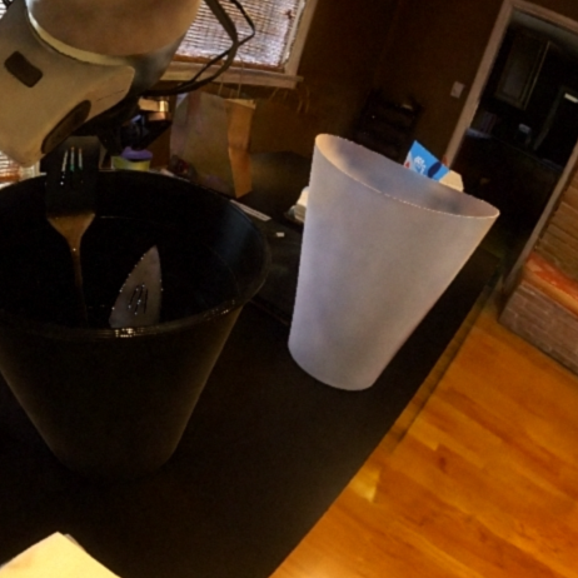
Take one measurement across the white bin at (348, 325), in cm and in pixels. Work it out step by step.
Real span ~ 34.7 cm
Edges: (315, 377), (410, 169)
Span in the image = sqrt((410 - 315)**2 + (377 - 169)**2) = 229 px
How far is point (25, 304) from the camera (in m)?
0.386
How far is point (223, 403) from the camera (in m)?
0.552
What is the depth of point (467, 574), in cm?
114.0
